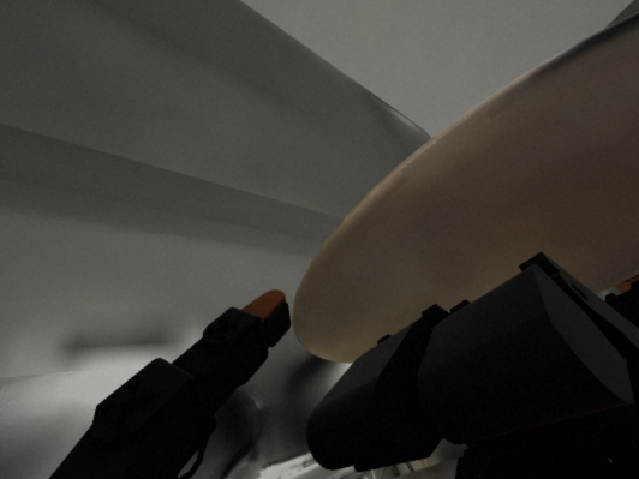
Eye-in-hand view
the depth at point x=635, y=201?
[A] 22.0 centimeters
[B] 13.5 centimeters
[B] 13.5 centimeters
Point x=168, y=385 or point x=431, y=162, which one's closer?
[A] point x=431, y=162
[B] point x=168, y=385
[A] point x=431, y=162
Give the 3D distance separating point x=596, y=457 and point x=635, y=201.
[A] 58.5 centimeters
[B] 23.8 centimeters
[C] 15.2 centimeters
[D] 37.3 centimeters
[C] 15.2 centimeters
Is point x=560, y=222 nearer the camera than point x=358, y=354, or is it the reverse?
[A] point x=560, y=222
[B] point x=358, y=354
[A] point x=560, y=222
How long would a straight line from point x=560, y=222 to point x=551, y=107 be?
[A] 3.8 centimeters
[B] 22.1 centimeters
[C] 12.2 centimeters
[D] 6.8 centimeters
[C] 12.2 centimeters
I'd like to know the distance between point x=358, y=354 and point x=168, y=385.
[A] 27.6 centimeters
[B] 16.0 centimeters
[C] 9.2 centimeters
[B] 16.0 centimeters
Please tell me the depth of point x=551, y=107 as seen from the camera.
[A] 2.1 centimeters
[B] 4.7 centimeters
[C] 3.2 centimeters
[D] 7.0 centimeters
[D] 7.0 centimeters
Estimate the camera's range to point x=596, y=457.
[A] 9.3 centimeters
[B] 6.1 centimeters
[B] 6.1 centimeters
